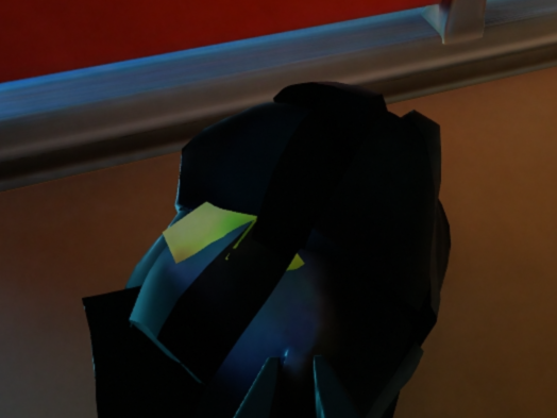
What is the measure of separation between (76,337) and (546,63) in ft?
1.968

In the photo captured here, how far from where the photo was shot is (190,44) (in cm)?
36.5

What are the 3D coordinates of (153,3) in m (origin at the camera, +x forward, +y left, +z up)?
(0.327, 0.110, 0.182)

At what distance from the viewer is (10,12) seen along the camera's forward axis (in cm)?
30.6

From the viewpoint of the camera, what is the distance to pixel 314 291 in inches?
4.45

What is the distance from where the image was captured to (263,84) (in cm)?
38.8

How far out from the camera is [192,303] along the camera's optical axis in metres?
0.126

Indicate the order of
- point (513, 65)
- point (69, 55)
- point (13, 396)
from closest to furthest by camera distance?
point (13, 396) → point (69, 55) → point (513, 65)

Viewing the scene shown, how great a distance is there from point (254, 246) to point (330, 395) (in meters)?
0.069

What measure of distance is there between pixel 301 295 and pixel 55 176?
38.7 cm

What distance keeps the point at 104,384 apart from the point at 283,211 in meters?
0.094

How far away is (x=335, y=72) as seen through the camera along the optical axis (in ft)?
1.303

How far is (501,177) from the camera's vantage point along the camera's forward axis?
35.5 centimetres

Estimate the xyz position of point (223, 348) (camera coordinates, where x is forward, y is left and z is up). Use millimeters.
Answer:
(143, 20, -52)

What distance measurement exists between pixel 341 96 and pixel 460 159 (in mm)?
270

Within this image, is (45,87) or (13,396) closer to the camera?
(13,396)

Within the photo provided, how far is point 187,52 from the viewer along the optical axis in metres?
0.409

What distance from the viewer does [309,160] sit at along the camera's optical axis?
0.154 meters

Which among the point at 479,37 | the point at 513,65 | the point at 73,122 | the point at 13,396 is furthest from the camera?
the point at 513,65

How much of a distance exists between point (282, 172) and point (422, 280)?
6.6 centimetres

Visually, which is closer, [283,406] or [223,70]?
[283,406]

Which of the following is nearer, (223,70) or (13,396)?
(13,396)

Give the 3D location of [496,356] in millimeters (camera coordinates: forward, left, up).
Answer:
(264, -157, -106)
